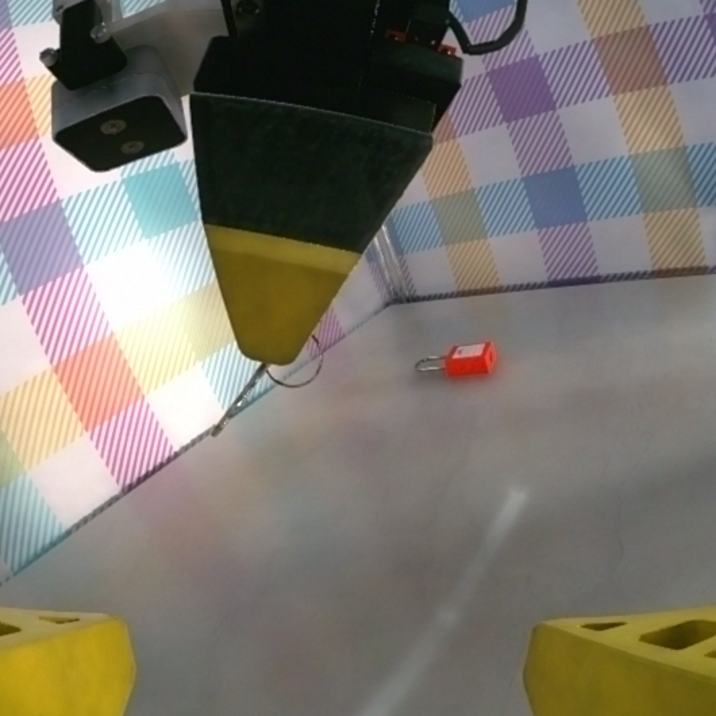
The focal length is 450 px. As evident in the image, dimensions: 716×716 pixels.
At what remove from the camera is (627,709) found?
3.3cm

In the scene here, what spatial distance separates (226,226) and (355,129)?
0.120 feet

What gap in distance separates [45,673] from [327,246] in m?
0.092

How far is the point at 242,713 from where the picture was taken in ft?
0.573

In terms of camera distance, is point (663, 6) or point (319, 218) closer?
point (319, 218)

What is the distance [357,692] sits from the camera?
0.577 feet

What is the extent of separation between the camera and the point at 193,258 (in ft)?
1.834

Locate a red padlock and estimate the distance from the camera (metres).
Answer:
(472, 353), 0.448 metres

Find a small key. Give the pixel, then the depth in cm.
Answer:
[241, 400], 12.8 cm

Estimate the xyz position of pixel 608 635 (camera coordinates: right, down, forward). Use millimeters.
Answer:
(33, 37, 45)

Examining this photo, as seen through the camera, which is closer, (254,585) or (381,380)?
(254,585)

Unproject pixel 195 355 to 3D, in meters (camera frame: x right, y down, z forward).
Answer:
(-0.212, -0.002, 0.559)

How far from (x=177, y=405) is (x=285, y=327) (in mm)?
485

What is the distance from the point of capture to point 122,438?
0.480 metres

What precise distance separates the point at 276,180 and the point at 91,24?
0.087 metres

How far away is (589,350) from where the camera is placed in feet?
1.329

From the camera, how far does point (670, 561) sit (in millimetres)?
175

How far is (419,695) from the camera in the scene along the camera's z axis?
16.6cm
